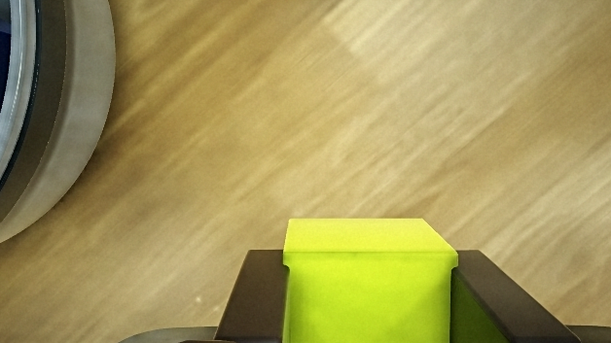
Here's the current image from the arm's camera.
If I'm looking through this camera, how far away is the point at <77, 0>, in cm? Number only.
Answer:
13.0
What distance separates the point at <546, 90> from the camera, in cm? Number only.
Answer:
16.4
Estimate the distance from the camera to the point at <311, 250>. I need it in cm. Number only.
Answer:
8.3
Between the point at <20, 307> and the point at <5, 74>, which is nearer the lens?
Answer:
point at <5, 74>
